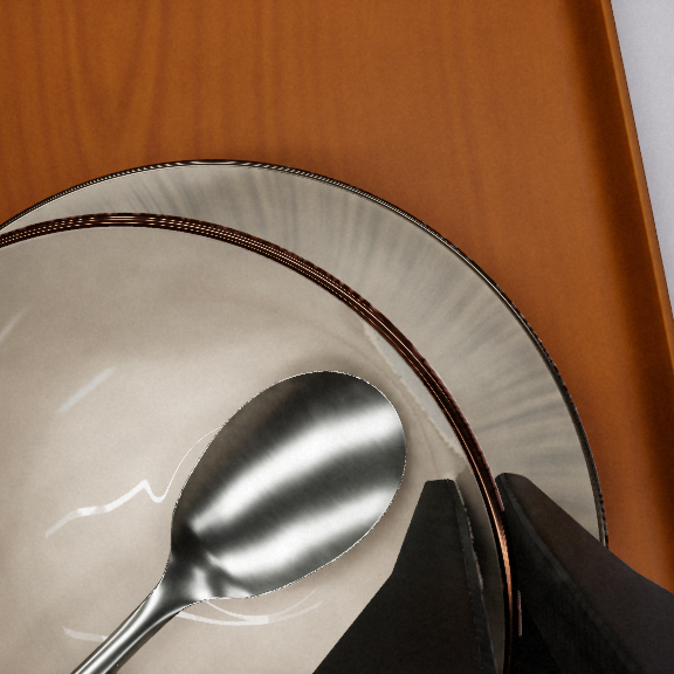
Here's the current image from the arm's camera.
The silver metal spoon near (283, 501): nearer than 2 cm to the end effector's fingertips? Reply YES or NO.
NO
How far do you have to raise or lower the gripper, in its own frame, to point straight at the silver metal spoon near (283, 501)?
down 1.4 cm
